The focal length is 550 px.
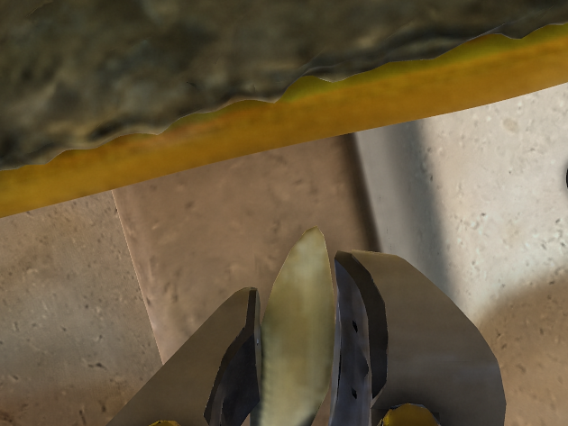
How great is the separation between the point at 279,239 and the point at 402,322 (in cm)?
8.1

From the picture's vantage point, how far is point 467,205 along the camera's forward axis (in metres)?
0.412

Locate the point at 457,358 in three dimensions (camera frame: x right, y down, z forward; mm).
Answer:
(25, 21, 80)

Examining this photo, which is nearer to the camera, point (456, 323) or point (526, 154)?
point (456, 323)

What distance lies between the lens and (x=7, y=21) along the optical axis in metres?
0.072

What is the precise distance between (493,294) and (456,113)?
14.1 centimetres

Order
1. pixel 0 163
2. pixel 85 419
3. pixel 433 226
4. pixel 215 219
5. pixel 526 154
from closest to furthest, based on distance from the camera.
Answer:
pixel 0 163 → pixel 215 219 → pixel 433 226 → pixel 526 154 → pixel 85 419

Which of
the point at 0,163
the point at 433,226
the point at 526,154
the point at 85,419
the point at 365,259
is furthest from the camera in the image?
the point at 85,419

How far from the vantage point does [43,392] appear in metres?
0.452

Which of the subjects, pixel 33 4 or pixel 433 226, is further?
pixel 433 226

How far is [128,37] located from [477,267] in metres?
0.392

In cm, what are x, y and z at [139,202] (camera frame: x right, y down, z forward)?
(-4.2, -0.3, 16.1)

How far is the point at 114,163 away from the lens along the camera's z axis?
0.074m

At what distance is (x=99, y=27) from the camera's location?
70 mm

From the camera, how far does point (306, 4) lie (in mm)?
66

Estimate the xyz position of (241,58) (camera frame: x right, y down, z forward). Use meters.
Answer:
(-0.005, -0.018, 0.065)

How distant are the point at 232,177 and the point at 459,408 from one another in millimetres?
97

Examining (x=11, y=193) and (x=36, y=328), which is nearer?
(x=11, y=193)

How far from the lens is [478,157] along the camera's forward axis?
41.3cm

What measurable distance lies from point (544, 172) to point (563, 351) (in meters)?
0.141

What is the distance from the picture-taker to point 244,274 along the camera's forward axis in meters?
0.163

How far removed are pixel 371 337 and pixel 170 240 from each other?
0.305ft

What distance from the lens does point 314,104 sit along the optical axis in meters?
0.069
